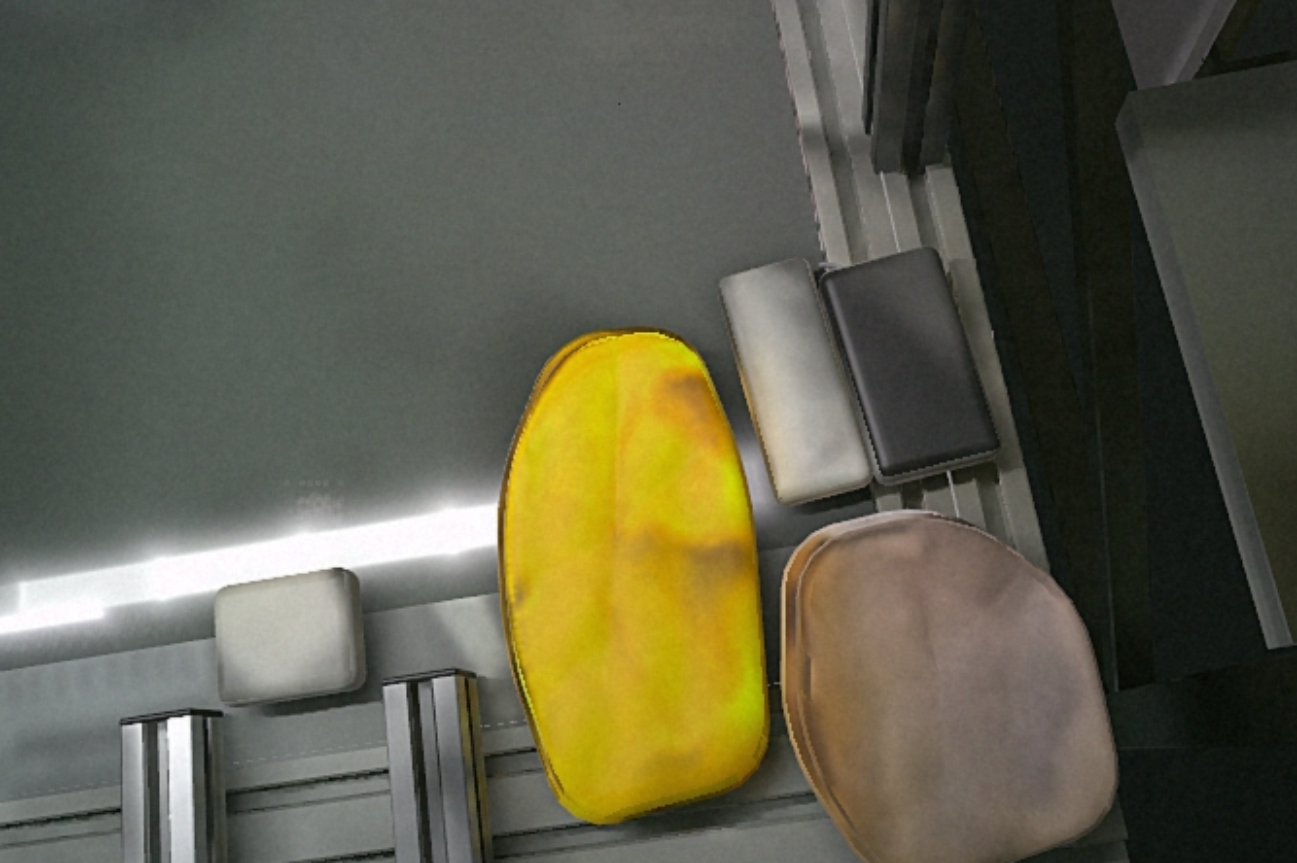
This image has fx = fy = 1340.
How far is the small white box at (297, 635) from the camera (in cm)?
53.1
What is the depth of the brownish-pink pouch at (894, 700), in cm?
47.6
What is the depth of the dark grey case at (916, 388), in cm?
53.5
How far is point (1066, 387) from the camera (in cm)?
108.8
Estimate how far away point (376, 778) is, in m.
0.539
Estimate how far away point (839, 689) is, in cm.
47.9
